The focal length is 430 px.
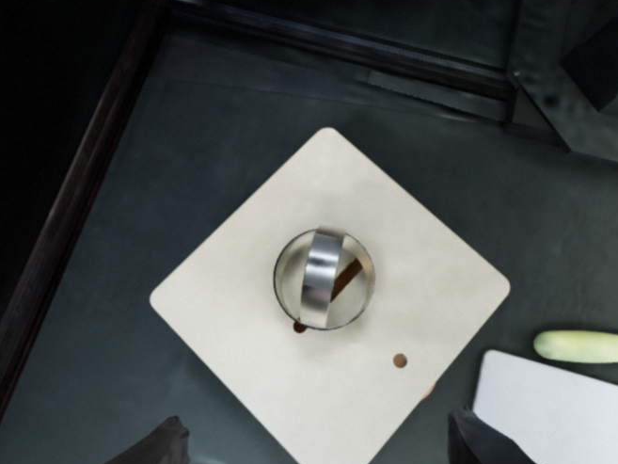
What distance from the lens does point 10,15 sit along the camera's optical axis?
0.284m

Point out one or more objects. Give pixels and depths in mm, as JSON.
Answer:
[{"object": "melon baller", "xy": [547, 347], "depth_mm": 317}, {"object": "steel biscuit cutter", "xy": [321, 280], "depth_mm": 162}]

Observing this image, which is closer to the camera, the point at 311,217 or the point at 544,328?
the point at 311,217

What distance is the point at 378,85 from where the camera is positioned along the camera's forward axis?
394 mm

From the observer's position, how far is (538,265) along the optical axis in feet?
1.144

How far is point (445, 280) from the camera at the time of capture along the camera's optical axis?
24.1 cm

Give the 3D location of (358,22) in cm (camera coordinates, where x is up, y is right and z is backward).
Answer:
(20.4, 4.9, -41.3)

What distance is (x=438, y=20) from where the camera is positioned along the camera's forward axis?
0.410 m

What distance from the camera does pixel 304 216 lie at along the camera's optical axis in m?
0.254

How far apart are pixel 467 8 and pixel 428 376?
360 mm

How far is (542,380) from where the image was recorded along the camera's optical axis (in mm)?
321

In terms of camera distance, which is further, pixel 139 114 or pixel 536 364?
pixel 139 114

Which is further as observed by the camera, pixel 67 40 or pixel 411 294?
pixel 67 40

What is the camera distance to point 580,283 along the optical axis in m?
0.344

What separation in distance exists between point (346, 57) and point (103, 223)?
10.30 inches

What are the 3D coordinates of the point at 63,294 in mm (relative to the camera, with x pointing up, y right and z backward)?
(-51, -200, -361)

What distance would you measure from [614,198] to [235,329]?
0.340 meters

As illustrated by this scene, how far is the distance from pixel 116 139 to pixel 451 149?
0.297 m
